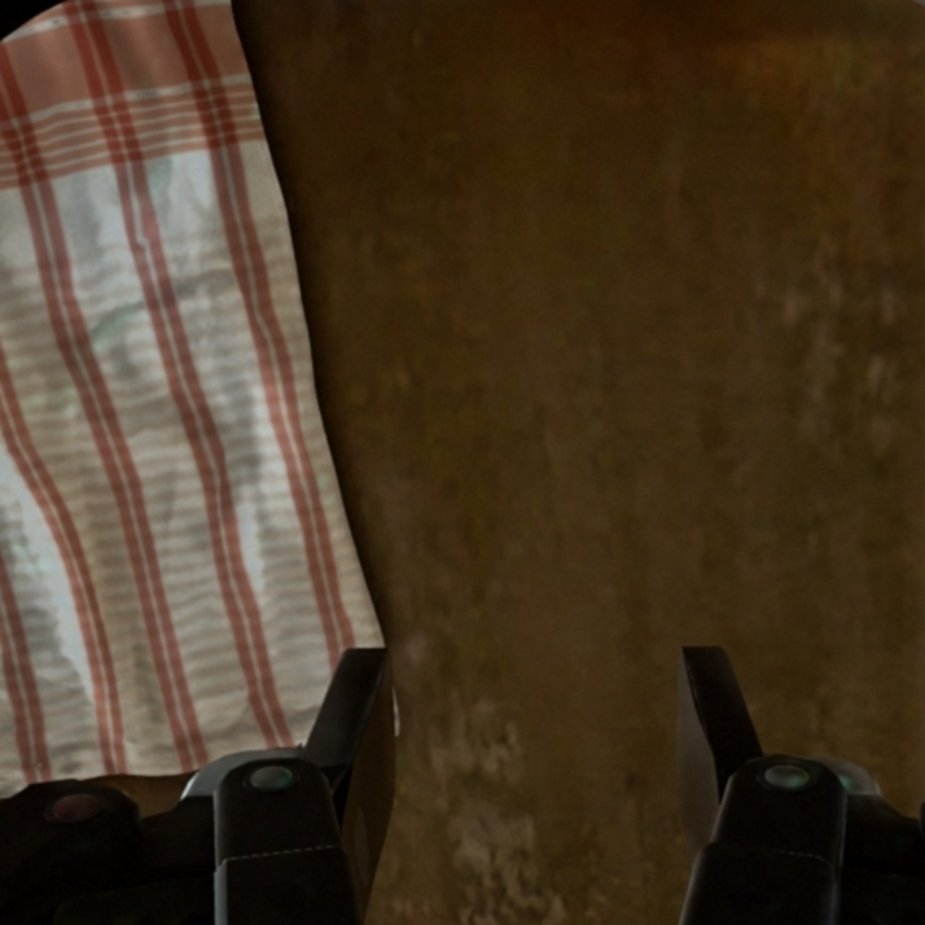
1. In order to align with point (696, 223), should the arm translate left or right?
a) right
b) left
a
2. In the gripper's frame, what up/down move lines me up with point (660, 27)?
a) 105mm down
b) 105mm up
b
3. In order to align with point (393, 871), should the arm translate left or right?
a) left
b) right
a
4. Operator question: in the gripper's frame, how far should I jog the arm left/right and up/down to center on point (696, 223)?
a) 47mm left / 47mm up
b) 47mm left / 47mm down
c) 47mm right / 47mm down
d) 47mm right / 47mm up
d
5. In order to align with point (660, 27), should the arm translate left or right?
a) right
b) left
a
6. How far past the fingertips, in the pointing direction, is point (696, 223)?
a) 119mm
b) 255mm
b
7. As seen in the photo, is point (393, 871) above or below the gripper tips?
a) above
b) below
b
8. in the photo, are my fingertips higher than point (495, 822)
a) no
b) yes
b
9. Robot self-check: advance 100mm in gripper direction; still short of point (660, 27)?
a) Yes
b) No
a
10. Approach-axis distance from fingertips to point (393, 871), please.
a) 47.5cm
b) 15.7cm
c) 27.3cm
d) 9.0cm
c
